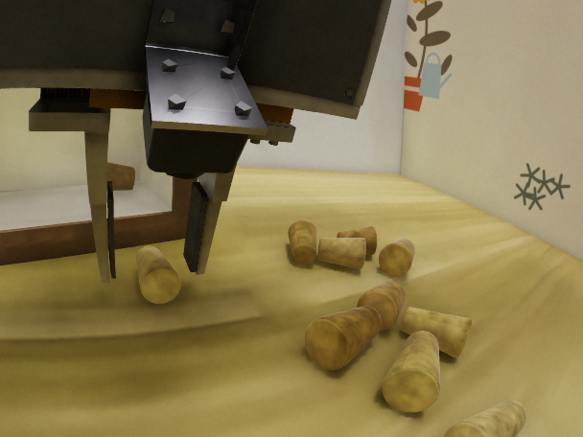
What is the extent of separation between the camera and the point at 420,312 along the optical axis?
151mm

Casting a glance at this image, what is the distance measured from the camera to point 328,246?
0.684ft

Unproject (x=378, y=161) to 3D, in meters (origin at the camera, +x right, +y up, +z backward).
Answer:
(0.159, 0.102, -0.566)

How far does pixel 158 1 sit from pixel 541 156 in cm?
50.7

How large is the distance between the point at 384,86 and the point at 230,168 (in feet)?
1.766

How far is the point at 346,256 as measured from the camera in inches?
8.12

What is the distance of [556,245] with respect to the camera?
14.40 inches

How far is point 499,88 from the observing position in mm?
404

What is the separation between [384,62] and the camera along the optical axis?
521 millimetres

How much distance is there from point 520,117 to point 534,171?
0.271 ft

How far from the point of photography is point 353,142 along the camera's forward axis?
0.524 metres

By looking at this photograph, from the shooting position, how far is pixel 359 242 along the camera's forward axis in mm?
208

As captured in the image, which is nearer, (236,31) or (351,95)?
(236,31)

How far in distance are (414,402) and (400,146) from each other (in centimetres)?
55.4

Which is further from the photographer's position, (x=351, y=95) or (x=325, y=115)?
(x=325, y=115)

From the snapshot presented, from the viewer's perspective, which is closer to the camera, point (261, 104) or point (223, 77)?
point (223, 77)

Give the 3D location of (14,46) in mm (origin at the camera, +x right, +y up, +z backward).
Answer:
(-73, 45, -54)
